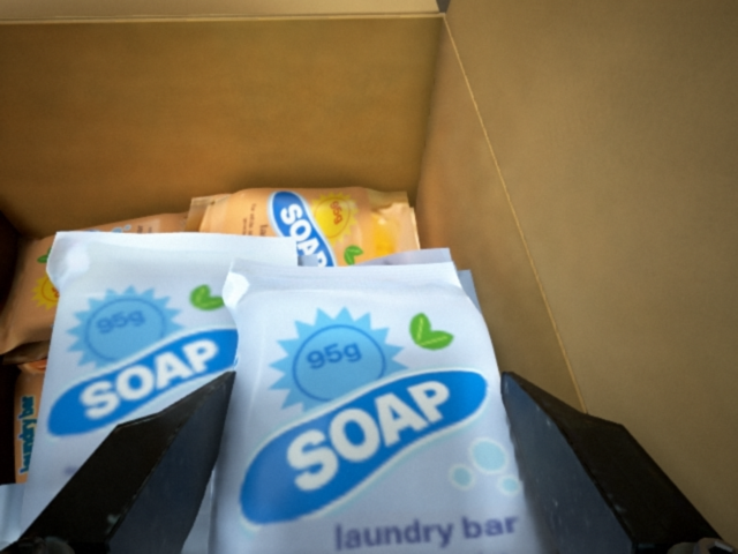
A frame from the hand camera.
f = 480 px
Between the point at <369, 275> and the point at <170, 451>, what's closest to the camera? point at <170, 451>
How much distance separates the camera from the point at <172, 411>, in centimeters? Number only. 9.1
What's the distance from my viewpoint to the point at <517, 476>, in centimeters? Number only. 10.7
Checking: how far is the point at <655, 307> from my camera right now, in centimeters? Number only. 9.9
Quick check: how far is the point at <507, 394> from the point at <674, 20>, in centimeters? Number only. 8.6
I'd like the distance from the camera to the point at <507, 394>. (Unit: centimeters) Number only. 11.4
